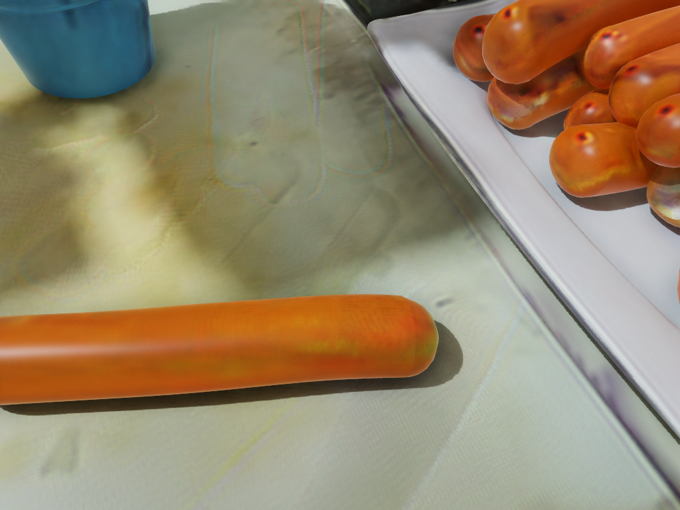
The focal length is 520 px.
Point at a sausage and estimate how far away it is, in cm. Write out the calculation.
Location: (598, 166)
Edges: (598, 123), (608, 193)
Span in the image = sqrt((608 - 598)**2 + (193 - 123)**2) = 71 px
True span ~ 2.6 cm
Depth = focal length * true span / span in the image = 520 * 2.6 / 71 = 19.0 cm
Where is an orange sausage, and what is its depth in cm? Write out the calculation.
Location: (90, 354)
Edges: (214, 302), (220, 390)
Span in the image = sqrt((220 - 214)**2 + (390 - 302)**2) = 88 px
True span ~ 2.3 cm
Depth = focal length * true span / span in the image = 520 * 2.3 / 88 = 13.6 cm
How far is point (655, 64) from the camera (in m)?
0.181
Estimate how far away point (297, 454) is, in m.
0.137
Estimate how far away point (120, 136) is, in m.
0.202
